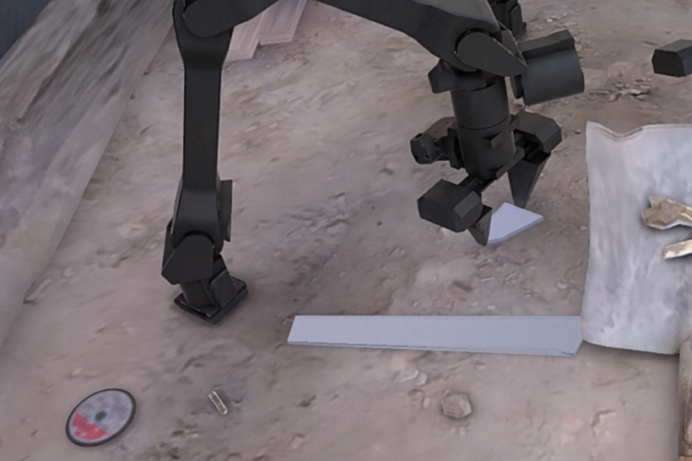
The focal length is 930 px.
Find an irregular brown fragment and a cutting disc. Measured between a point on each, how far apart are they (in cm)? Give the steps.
Irregular brown fragment: at (683, 214), depth: about 94.0 cm
Cutting disc: at (97, 420), depth: about 98.6 cm
Difference in the image plane: about 64.6 cm
Depth difference = 98.6 - 94.0 = 4.6 cm
Straight-line distance = sqrt(difference in the image plane^2 + depth difference^2) = sqrt(64.6^2 + 4.6^2) = 64.8 cm
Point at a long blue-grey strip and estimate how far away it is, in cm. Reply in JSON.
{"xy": [558, 343], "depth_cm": 92.7}
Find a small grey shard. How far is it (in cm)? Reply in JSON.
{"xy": [508, 218], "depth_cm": 106.4}
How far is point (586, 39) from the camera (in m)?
1.362
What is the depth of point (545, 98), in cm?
92.7
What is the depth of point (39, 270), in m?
1.206
